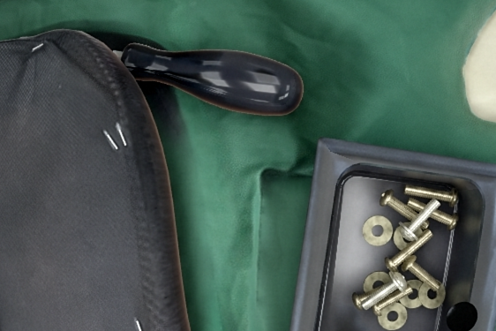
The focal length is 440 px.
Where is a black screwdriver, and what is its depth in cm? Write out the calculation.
Location: (278, 95)
Edge pixels: (202, 100), (212, 49)
Size in the image = √((212 - 202)² + (100 - 49)²) = 52 px
Real size ≈ 2.9 cm
Depth = focal length × real size / size in the image = 440 × 2.9 / 52 = 24.5 cm
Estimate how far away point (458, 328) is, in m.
0.207
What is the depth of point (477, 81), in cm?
25.9
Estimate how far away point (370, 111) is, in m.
0.256
